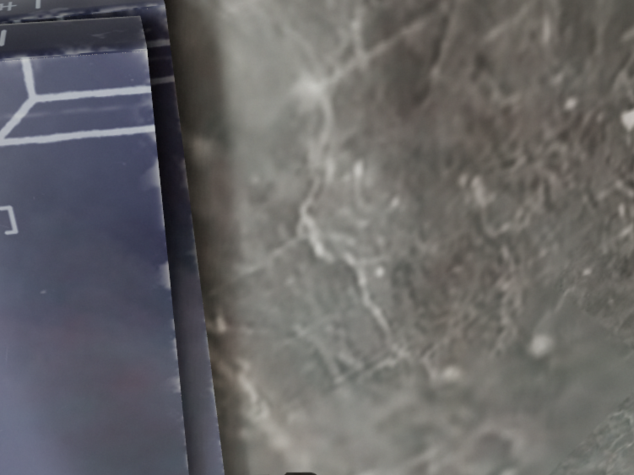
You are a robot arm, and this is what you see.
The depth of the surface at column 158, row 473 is 0.121 m.
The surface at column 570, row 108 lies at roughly 0.132 m from the camera.
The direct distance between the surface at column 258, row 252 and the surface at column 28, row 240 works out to 0.047 m.
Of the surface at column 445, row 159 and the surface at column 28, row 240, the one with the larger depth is the surface at column 445, row 159.
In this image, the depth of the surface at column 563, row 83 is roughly 0.128 m.
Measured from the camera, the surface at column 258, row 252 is 0.130 m away.
